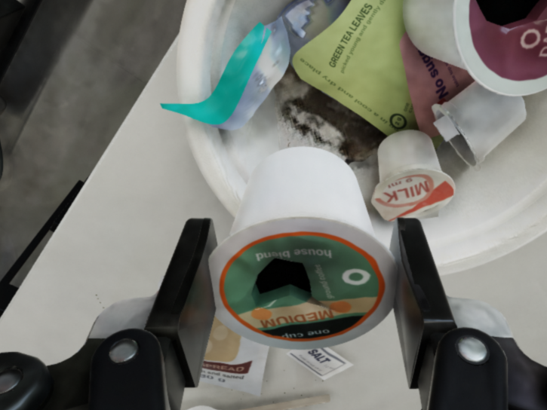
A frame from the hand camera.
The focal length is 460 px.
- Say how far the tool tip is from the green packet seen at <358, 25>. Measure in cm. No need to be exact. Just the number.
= 8
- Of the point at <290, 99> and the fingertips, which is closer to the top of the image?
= the point at <290, 99>
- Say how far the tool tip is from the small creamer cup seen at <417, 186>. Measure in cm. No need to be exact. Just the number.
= 7
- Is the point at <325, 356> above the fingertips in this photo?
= no
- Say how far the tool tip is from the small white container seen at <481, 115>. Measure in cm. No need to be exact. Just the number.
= 9
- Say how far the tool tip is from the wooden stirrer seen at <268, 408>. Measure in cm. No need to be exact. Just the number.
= 24
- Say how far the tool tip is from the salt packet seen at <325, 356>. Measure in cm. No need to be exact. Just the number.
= 20
